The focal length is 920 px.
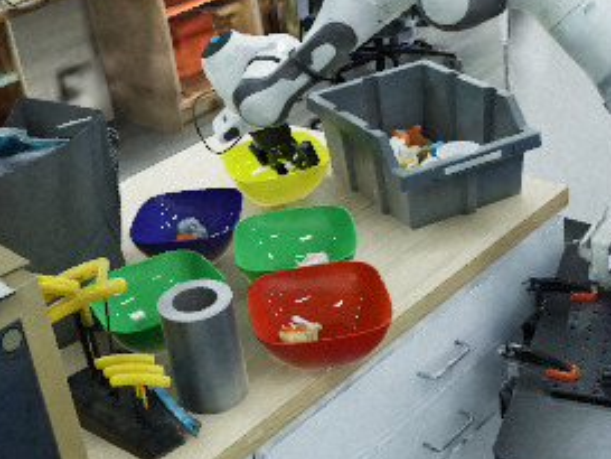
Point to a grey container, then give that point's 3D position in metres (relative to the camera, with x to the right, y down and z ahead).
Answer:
(361, 106), at (0.109, -0.246, 1.856)

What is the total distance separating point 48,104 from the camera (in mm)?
1612

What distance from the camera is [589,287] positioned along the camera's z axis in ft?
5.174

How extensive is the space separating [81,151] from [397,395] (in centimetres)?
62.1

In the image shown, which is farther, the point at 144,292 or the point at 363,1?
the point at 144,292

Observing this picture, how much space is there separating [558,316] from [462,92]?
0.470 metres

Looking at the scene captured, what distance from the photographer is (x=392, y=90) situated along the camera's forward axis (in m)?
1.875

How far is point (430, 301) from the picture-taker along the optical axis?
146.6 cm

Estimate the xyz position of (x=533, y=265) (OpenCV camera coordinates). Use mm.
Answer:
(393, 61, 1675)

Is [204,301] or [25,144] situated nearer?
[204,301]

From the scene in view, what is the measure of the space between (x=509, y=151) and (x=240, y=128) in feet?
1.524

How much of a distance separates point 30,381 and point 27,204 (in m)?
0.417

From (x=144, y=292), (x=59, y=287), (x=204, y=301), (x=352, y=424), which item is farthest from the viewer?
(x=144, y=292)

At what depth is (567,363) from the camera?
1408mm

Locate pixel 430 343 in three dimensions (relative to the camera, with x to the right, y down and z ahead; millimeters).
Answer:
(193, 179, 1485)

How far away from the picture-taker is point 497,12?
1261 millimetres

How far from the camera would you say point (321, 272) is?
140.9cm

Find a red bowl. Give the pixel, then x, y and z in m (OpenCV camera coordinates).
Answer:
(348, 292), at (0.062, 0.094, 1.409)

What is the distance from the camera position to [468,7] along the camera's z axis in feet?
4.089
